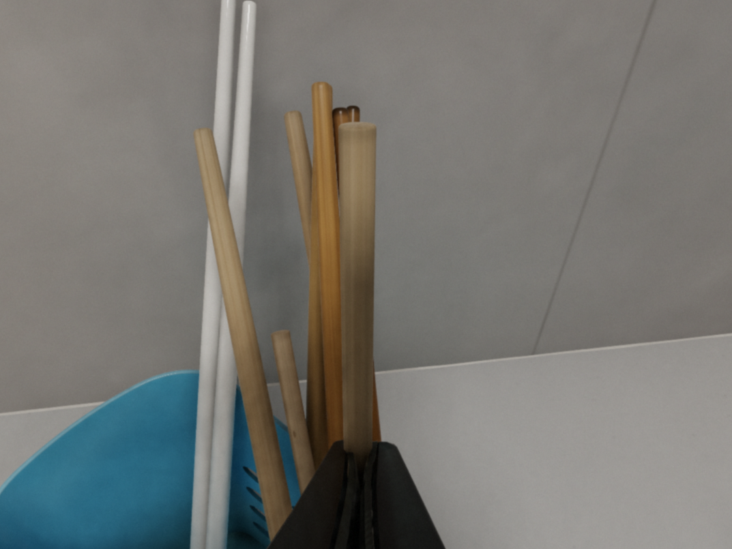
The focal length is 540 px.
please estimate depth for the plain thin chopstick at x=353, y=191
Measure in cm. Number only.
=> 7
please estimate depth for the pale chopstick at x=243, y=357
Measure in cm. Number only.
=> 13
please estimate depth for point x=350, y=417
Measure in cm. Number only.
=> 8
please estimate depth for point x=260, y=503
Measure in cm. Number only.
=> 22
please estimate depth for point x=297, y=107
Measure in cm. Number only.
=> 22
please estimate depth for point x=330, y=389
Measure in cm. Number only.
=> 13
